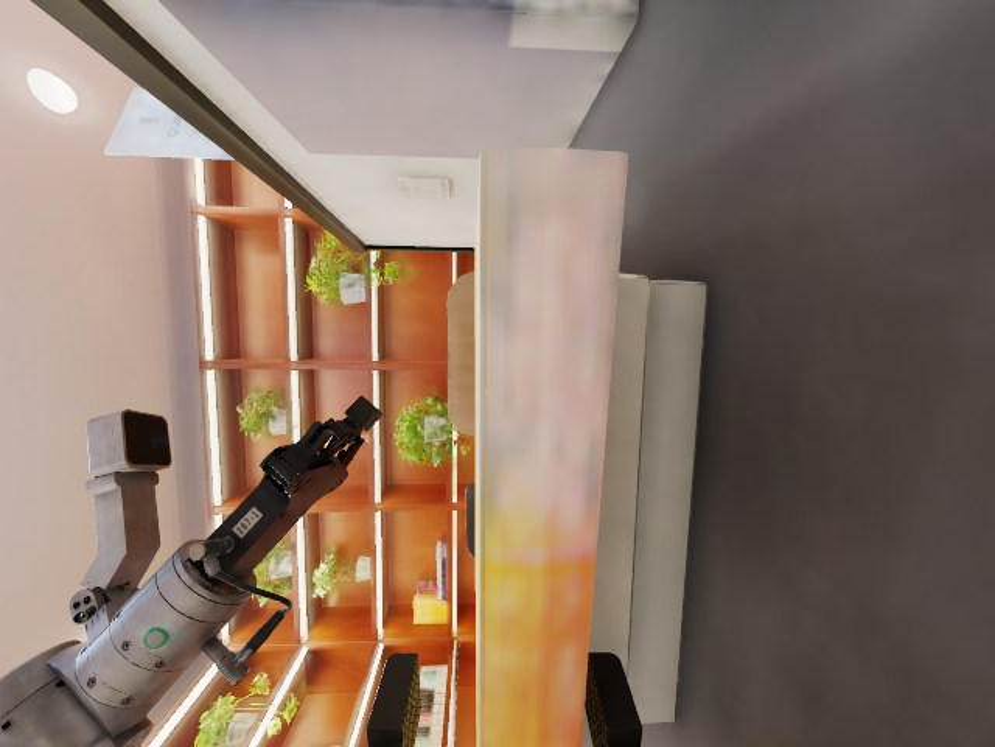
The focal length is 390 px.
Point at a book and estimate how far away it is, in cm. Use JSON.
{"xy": [524, 683], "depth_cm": 7.1}
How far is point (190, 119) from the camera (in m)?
0.463
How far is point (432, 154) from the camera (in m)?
0.345
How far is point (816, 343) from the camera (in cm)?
9.1
